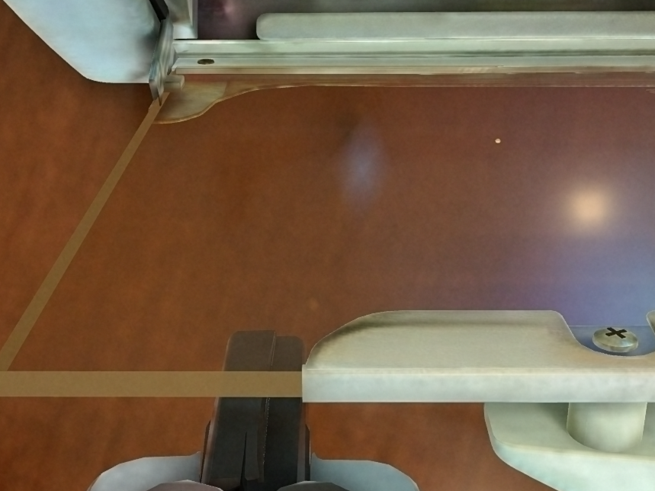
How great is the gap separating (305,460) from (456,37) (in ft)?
0.582

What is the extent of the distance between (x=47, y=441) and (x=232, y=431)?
0.195 meters

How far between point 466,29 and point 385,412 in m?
0.108

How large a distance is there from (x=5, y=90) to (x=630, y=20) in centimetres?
17.9

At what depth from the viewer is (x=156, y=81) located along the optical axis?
0.237 metres

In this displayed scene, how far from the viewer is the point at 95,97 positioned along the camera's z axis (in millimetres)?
310

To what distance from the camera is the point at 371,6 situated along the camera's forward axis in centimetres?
28.2

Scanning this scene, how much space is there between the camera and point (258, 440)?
0.113 metres

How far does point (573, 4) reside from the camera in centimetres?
28.2

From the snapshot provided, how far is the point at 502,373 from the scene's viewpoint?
0.386 feet

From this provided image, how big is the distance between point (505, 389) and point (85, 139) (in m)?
0.216

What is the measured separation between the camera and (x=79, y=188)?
305 mm

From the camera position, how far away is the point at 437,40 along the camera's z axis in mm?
270

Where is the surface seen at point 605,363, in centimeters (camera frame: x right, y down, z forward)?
(3.2, 1.4, 11.9)

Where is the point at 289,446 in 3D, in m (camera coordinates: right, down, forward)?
(-0.004, 0.022, 0.113)

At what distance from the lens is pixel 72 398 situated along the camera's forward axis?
0.972 ft

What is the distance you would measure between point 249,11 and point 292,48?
1.8cm

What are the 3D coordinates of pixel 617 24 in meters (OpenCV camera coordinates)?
(0.075, -0.057, 0.271)
